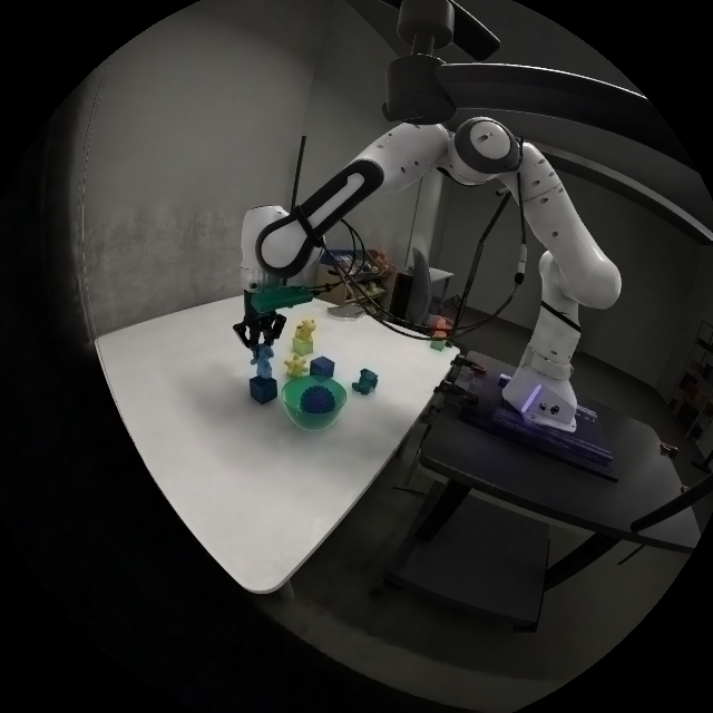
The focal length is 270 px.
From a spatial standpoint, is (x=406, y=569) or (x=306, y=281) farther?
(x=306, y=281)

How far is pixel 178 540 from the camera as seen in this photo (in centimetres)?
80.1

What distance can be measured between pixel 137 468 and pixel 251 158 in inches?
71.40

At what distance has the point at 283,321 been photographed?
2.070ft

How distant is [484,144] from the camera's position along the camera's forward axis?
284 mm

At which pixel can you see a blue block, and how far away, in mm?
(256, 387), 653 mm

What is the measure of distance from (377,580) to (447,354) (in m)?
1.029

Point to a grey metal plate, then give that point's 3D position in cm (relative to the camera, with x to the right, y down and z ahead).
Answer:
(344,313), at (-5.9, -21.5, 133.4)

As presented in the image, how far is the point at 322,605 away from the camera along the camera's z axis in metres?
0.715

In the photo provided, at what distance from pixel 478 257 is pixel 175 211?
4.611 ft

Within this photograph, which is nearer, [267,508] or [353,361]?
[267,508]

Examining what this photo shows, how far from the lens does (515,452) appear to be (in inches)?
18.26

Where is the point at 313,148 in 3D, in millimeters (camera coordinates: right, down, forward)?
(-312, -1511, 1526)

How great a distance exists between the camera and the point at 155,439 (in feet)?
1.568

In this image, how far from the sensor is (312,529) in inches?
15.44

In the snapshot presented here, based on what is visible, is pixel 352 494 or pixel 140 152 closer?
pixel 352 494

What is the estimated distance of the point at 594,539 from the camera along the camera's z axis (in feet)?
1.665

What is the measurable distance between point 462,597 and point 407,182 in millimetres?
1221

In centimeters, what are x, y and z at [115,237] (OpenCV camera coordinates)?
(-101.3, -49.8, 72.1)
